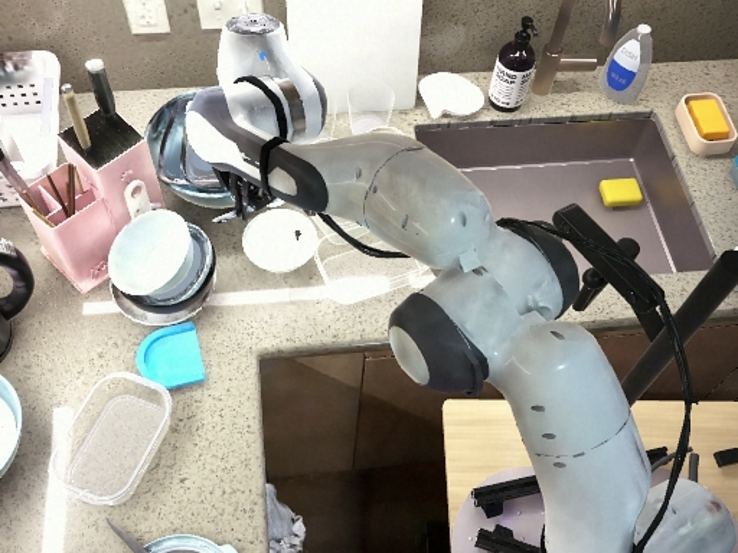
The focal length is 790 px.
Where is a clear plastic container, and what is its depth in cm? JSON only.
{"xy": [85, 452], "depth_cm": 121.4}
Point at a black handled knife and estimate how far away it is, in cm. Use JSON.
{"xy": [100, 75], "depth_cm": 116.9}
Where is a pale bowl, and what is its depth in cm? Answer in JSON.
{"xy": [163, 245], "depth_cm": 134.2}
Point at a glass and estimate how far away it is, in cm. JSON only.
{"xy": [379, 97], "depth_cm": 156.3}
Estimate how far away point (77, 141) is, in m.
1.242
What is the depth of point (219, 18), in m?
1.483
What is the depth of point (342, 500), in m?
2.061
